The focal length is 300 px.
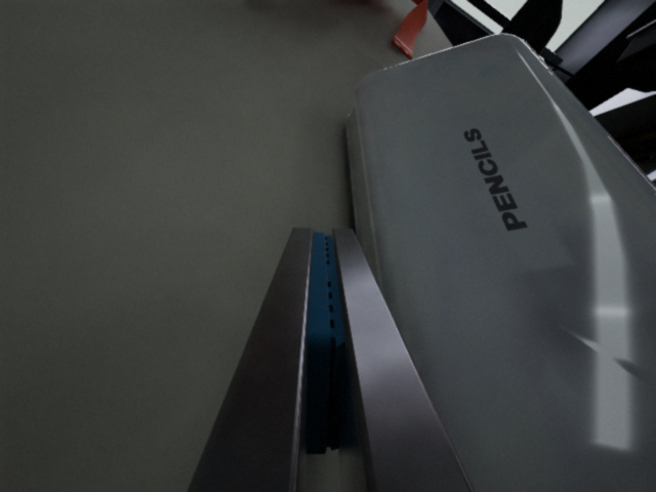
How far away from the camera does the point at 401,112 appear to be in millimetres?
139

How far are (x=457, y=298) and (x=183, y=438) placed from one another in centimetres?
8.4

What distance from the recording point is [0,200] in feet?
0.292

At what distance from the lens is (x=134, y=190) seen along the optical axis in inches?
4.25

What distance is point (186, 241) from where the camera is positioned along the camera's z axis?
0.106m

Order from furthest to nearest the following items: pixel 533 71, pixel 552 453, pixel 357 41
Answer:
pixel 357 41 → pixel 533 71 → pixel 552 453

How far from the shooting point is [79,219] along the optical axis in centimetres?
9.5

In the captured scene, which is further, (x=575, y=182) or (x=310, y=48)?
(x=310, y=48)

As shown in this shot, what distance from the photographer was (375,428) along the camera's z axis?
25 millimetres

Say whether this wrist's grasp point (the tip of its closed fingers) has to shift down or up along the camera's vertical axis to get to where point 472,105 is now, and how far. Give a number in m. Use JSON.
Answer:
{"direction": "up", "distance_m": 0.067}

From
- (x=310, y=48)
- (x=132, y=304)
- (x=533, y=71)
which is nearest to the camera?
(x=132, y=304)

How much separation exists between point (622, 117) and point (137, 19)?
0.278m

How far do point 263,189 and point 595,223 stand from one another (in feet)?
0.387

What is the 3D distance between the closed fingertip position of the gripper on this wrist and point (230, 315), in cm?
3.9

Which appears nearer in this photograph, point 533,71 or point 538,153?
point 538,153

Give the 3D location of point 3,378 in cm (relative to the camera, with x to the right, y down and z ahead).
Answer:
(-7.7, 3.2, 7.1)

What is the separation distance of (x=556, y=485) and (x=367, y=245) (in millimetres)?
85

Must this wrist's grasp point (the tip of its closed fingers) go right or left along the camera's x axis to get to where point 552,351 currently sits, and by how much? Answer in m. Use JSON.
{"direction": "right", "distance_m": 0.057}

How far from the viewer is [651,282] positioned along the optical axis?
2.92 inches

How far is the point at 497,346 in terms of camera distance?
0.076 meters

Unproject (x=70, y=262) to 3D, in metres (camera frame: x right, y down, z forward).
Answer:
(-0.077, 0.005, 0.088)

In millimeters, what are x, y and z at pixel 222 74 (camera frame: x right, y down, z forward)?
(-58, -94, 163)

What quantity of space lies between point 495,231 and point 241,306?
0.087 metres

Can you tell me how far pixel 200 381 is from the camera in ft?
0.284

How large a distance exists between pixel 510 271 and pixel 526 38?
1.631 meters

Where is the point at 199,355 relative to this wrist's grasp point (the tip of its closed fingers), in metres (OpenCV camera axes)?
(-0.037, 0.027, 0.005)

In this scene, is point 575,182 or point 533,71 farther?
point 533,71
